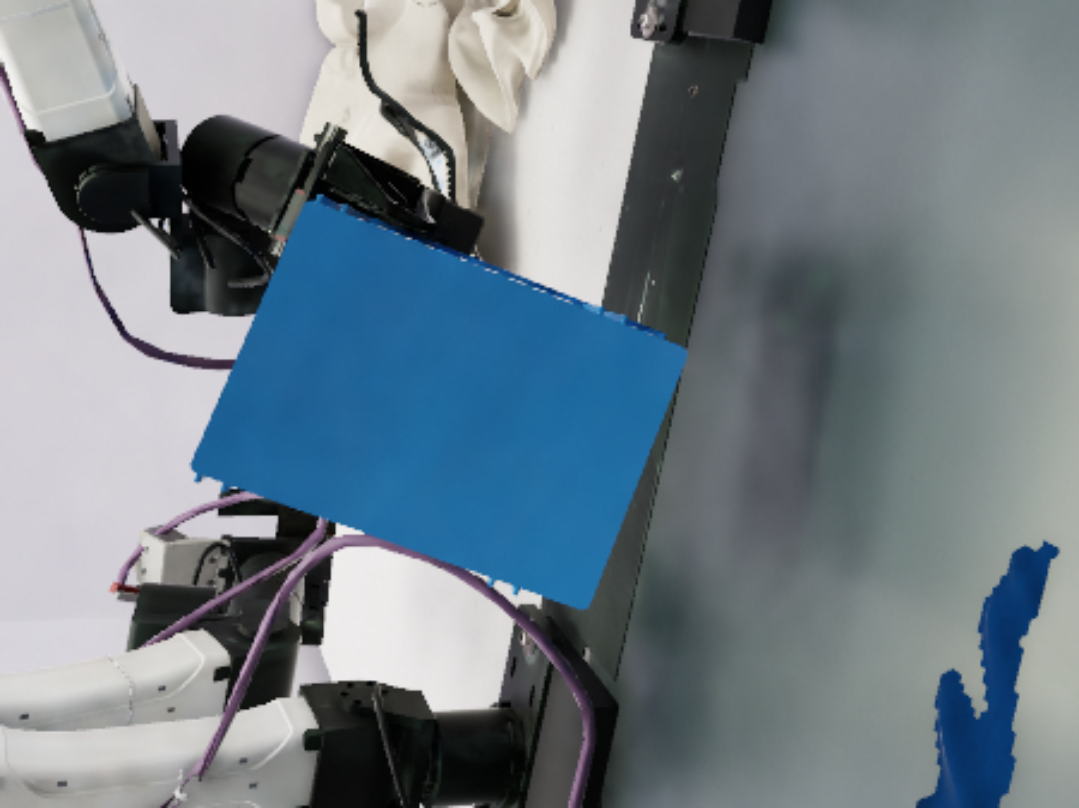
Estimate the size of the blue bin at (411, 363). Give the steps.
Actual size ≈ 19.1 cm
Edge pixels: (247, 334), (635, 489)
Apparent size = √((635 − 247)² + (489 − 334)²) = 418 px
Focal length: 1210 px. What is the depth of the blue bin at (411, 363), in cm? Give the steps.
Distance from the camera = focal length × actual size / apparent size = 1210 × 19.1 / 418 = 55.3 cm
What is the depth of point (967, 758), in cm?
50.1
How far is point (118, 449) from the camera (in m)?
1.448
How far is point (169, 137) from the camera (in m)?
0.738
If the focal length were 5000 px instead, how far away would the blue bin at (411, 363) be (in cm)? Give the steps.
Distance from the camera = focal length × actual size / apparent size = 5000 × 19.1 / 418 = 228.5 cm
